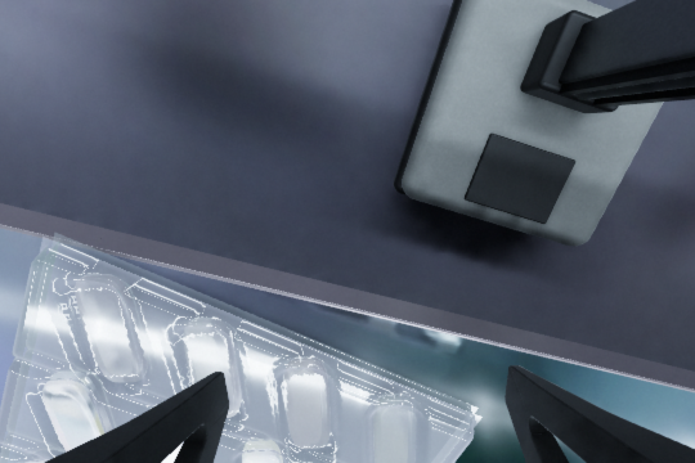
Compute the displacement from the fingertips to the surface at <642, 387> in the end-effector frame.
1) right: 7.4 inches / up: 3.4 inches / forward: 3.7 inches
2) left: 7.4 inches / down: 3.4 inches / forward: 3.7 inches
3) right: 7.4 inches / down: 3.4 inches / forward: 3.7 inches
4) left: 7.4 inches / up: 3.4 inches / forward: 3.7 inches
3
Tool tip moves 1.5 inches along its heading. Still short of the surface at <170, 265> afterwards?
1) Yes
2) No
1
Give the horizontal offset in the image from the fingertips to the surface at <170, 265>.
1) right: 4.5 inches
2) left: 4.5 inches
2
